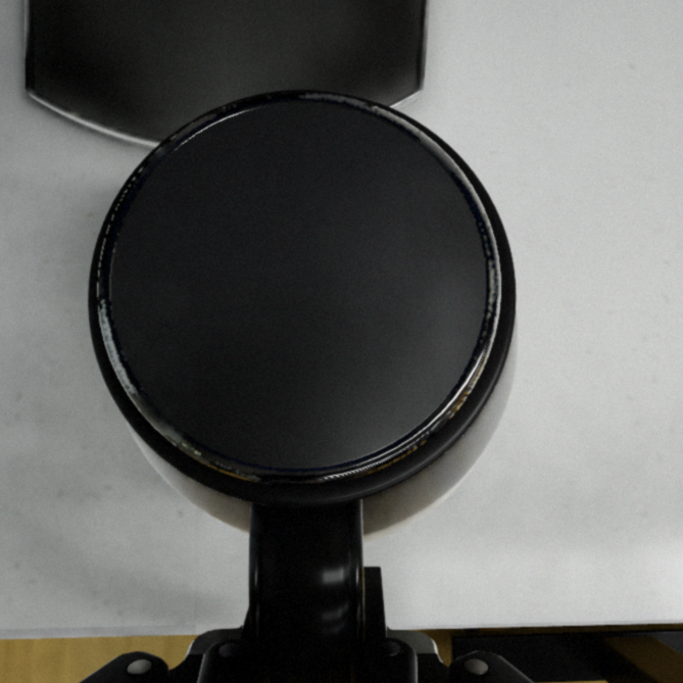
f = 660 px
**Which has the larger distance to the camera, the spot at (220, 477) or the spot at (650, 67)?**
The spot at (650, 67)

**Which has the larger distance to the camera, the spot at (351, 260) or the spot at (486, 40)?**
The spot at (486, 40)

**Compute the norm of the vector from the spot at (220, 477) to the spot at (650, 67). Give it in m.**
~0.340 metres

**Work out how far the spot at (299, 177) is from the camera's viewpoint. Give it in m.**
~0.135 metres

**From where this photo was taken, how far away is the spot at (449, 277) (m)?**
~0.132 metres

